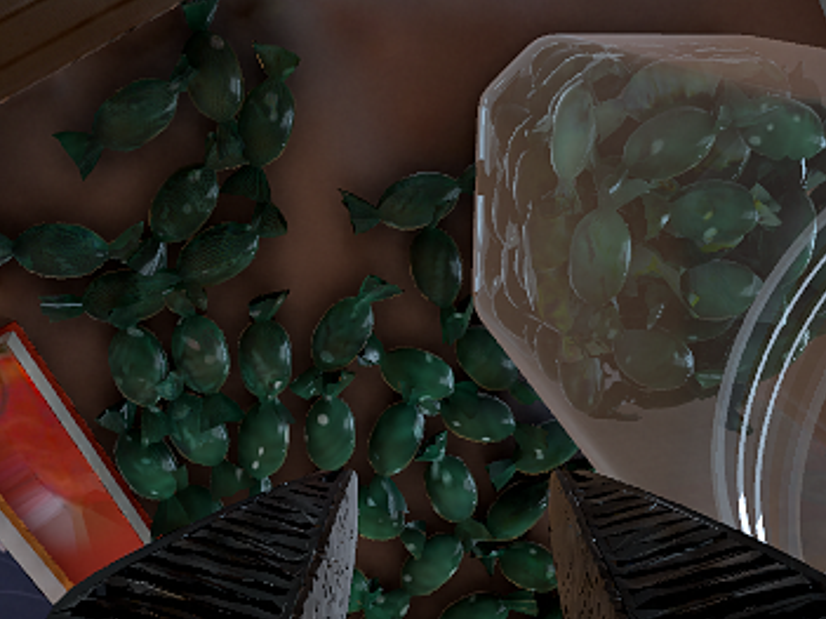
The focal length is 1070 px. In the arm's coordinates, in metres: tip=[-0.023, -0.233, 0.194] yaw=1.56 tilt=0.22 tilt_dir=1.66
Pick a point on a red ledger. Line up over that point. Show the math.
Red ledger: at (55, 453)
Going straight down, the gripper lands at: (310, 194)
Offset right in the image: about -0.083 m
Offset up in the image: about -0.073 m
Image right, in the arm's axes = (cos(yaw), sin(yaw)) = (cos(1.56), sin(1.56)) = (0.011, 1.000)
Image up, in the arm's axes = (-sin(yaw), cos(yaw)) = (-1.000, 0.011)
Move = offset right * image right + offset up * image up = -0.083 * (0.011, 1.000) + (-0.073) * (-1.000, 0.011) = (0.072, -0.084) m
Goal = tip + move = (-0.023, -0.233) + (0.072, -0.084) = (0.049, -0.317) m
Length of the move = sqrt(0.072^2 + (-0.084)^2) = 0.111 m
Lined up to begin with (within 0.02 m)? 0.111 >= 0.02, so no
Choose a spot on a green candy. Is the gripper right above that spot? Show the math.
Green candy: at (177, 215)
Going straight down, the gripper lands at: (310, 194)
Offset right in the image: about -0.042 m
Offset up in the image: about -0.001 m
Image right, in the arm's axes = (cos(yaw), sin(yaw)) = (cos(1.56), sin(1.56)) = (0.011, 1.000)
Image up, in the arm's axes = (-sin(yaw), cos(yaw)) = (-1.000, 0.011)
Move = offset right * image right + offset up * image up = -0.042 * (0.011, 1.000) + (-0.001) * (-1.000, 0.011) = (0.001, -0.042) m
Goal = tip + move = (-0.023, -0.233) + (0.001, -0.042) = (-0.022, -0.275) m
Length of the move = sqrt(0.001^2 + (-0.042)^2) = 0.042 m
Lined up (within 0.02 m)? 0.042 >= 0.02, so no
